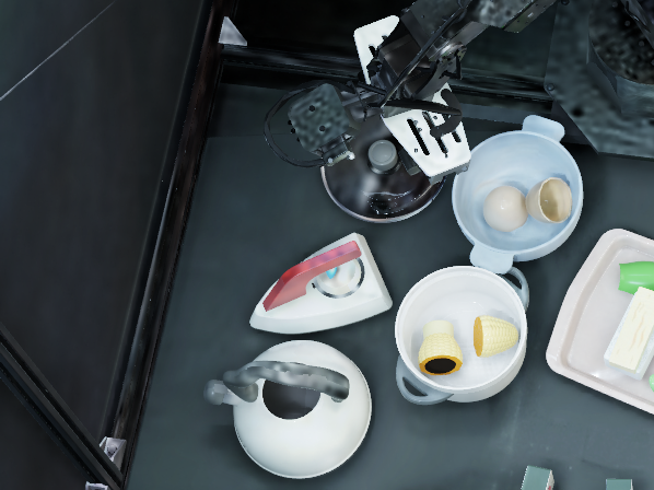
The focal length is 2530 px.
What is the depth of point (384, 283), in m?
2.317
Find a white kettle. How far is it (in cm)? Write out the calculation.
Location: (307, 399)
Opposite edges: (242, 448), (353, 363)
Span in the image = √((353 − 242)² + (448 − 363)²) = 140 px
True span ≈ 12.4 cm
Depth = focal length × true span ÷ span in the image = 2530 × 12.4 ÷ 140 = 224.1 cm
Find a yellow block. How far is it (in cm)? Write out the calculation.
Location: (652, 308)
Opposite edges: (621, 369), (653, 291)
Span in the image = √((653 − 621)² + (369 − 291)²) = 84 px
True span ≈ 7.7 cm
Depth = focal length × true span ÷ span in the image = 2530 × 7.7 ÷ 84 = 231.9 cm
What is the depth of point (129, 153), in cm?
225.1
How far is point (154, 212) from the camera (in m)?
2.366
